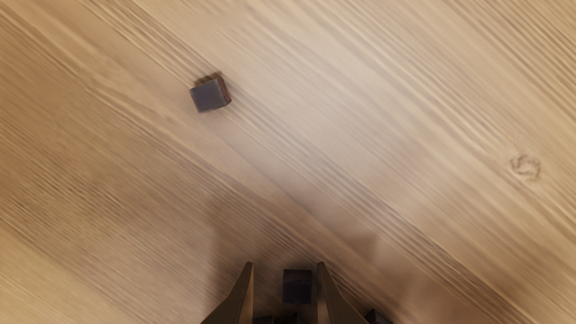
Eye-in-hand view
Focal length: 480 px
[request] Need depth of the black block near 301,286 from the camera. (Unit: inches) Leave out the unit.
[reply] 7.7
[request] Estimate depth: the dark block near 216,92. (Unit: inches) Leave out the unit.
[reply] 6.9
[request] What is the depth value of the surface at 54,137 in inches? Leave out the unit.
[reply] 7.6
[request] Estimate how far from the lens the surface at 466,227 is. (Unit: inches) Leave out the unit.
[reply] 7.8
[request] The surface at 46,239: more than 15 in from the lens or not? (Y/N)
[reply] N.
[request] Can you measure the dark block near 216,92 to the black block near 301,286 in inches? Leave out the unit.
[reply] 3.4
